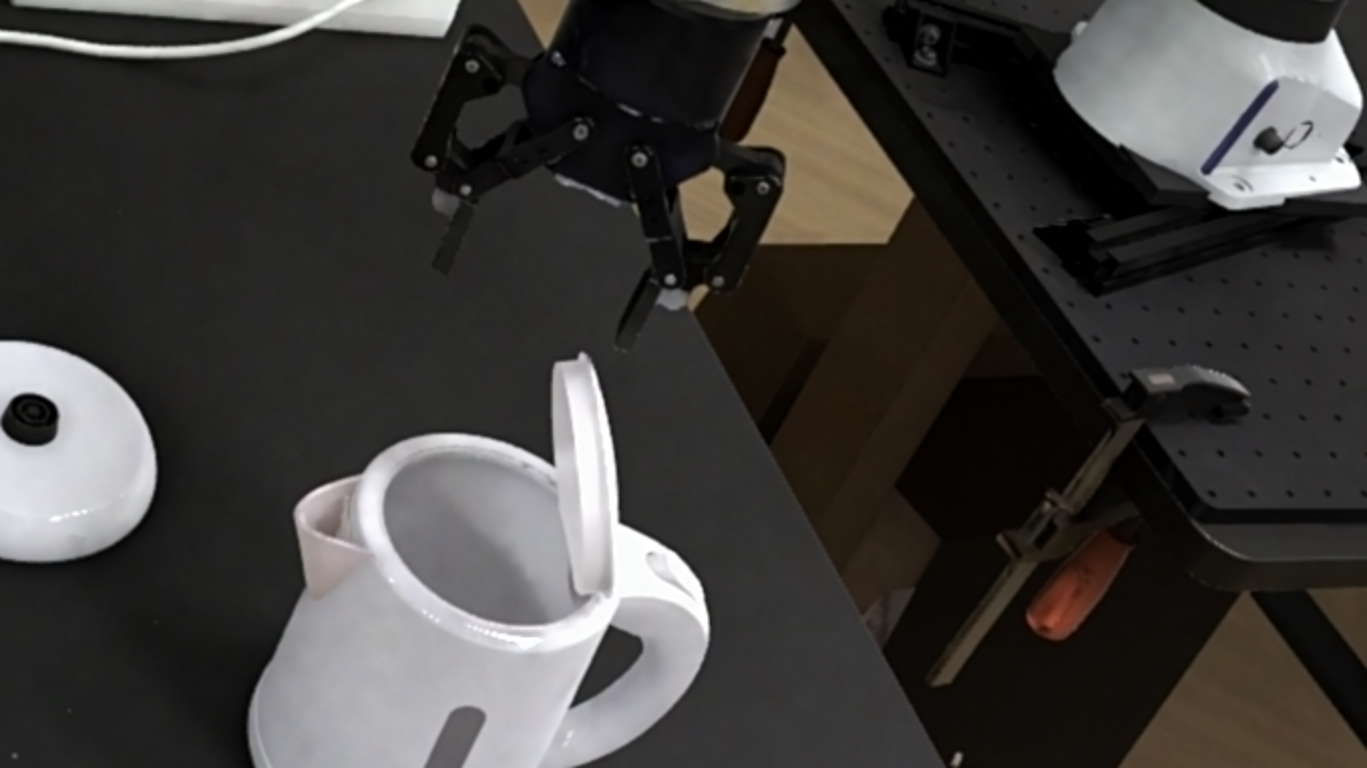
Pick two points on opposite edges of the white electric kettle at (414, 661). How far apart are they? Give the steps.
Real size ≈ 20.7 cm
Edge pixels: (249, 745), (654, 540)
Apparent size = √((654 - 249)² + (745 - 540)²) = 454 px
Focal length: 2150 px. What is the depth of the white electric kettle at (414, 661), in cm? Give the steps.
Depth = focal length · real size / apparent size = 2150 · 20.7 / 454 = 98.0 cm
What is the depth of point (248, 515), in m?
1.107
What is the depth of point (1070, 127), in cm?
146.9
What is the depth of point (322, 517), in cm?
92.9
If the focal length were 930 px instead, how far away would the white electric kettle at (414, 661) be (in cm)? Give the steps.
Depth = focal length · real size / apparent size = 930 · 20.7 / 454 = 42.4 cm
